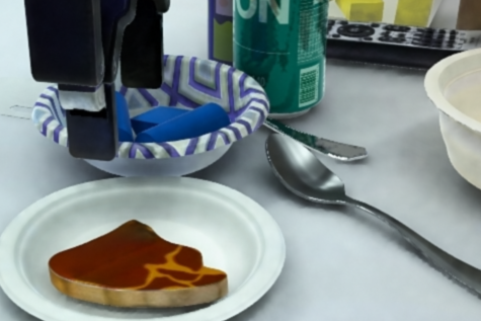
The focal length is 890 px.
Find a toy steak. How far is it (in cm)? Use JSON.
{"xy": [166, 274], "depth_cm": 44.3}
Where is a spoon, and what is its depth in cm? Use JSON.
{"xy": [292, 163], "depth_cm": 55.1}
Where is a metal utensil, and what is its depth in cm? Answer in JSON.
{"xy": [330, 152], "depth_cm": 58.0}
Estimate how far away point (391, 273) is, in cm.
46.9
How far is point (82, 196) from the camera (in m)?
0.518
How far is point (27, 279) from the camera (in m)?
0.451
